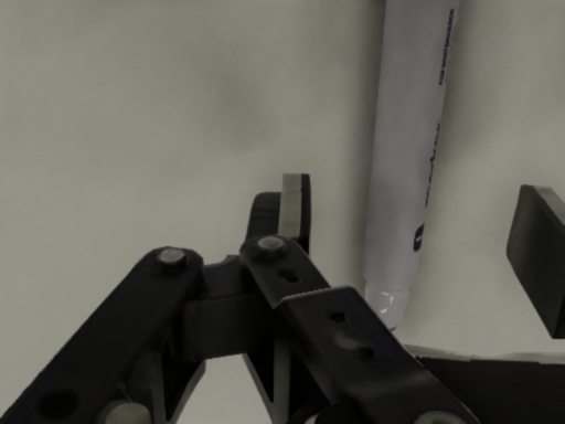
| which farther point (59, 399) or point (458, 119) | Point (458, 119) |
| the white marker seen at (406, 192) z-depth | 16.9 centimetres |
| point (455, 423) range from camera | 6.9 centimetres |
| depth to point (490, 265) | 19.8 centimetres |
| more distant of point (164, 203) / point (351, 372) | Point (164, 203) |
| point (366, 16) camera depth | 16.6 centimetres |
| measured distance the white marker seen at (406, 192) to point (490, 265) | 4.8 centimetres |
